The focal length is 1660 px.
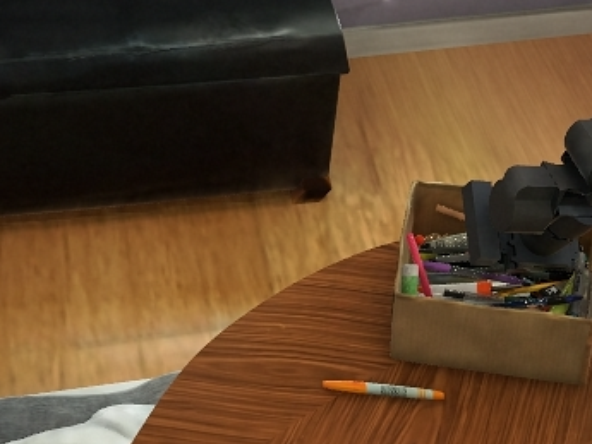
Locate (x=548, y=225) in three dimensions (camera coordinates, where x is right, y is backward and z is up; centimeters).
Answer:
(27.4, -180.0, -0.4)

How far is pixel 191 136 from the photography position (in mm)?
3357

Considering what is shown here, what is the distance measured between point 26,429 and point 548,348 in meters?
0.917

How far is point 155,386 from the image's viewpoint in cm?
254.6

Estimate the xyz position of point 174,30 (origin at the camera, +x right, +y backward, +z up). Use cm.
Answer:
(-23.6, -323.8, 37.3)

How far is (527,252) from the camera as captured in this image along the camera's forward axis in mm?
1849

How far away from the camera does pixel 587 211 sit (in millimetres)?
1766

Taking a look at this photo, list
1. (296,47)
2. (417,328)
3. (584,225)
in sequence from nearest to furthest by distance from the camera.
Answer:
(584,225)
(417,328)
(296,47)

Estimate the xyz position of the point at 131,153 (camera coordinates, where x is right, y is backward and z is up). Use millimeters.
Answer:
(-332, -3364, 138)

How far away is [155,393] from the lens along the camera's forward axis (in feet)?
8.297

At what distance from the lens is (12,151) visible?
3.305 meters

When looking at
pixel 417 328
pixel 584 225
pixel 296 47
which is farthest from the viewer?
pixel 296 47

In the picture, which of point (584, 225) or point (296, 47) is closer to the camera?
point (584, 225)

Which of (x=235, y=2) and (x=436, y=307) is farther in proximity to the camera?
(x=235, y=2)

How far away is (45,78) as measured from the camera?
3189 mm

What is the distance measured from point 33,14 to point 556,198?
1.752 metres

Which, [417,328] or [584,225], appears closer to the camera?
[584,225]

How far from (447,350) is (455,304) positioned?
7.4 centimetres

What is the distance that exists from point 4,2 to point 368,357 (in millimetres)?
1616

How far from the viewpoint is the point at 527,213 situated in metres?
1.742

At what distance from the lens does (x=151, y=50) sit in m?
3.197

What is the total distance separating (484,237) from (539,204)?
0.082m

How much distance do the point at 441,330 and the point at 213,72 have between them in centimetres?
146.6
